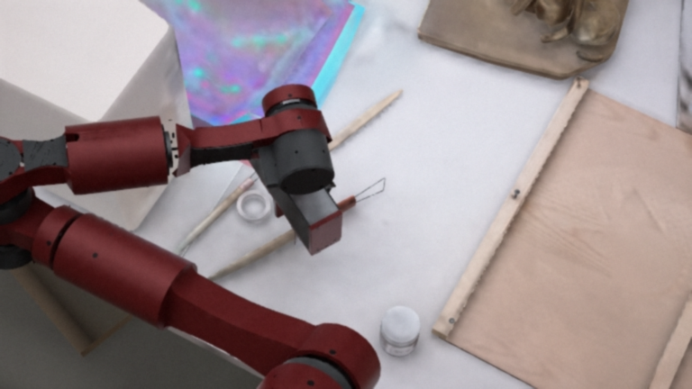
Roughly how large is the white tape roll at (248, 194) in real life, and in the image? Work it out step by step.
Physical span ≈ 4.7 cm
Opposite edges: (253, 190), (253, 224)
Span in the image = 224 - 190 = 34 px
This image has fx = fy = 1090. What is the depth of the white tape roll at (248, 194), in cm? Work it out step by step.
Depth = focal length · physical span / span in the image = 1090 · 4.7 / 34 = 150.7 cm
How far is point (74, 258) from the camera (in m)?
1.067
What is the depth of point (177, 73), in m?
1.342
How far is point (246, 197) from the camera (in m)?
1.473
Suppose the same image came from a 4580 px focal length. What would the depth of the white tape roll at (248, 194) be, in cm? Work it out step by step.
Depth = focal length · physical span / span in the image = 4580 · 4.7 / 34 = 633.1 cm
